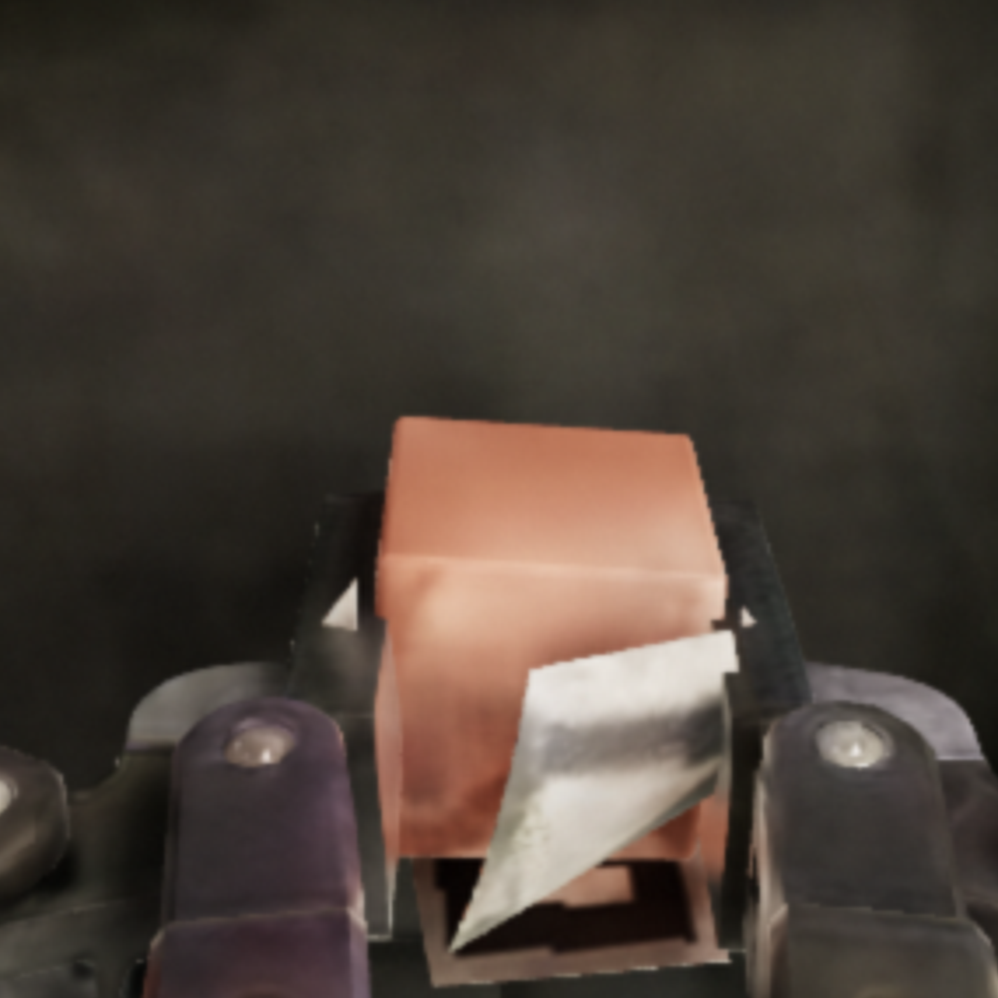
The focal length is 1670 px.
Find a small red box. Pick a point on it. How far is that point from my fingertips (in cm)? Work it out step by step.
Where the fingertips would meet: pixel (535, 579), depth ≈ 16.0 cm
Small red box: pixel (593, 712), depth ≈ 12.7 cm
Ahead = object depth - fingertip depth = 12.7 - 16.0 = -3.3 cm
Right of the fingertips ≈ 0.4 cm
Down from the fingertips ≈ 0.4 cm
Straight-line distance = sqrt(ahead^2 + right^2 + down^2) = sqrt((-3.3)^2 + 0.4^2 + 0.4^2) = 3.3 cm
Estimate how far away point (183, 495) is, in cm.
19.4
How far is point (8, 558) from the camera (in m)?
0.196
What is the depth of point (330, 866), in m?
0.102
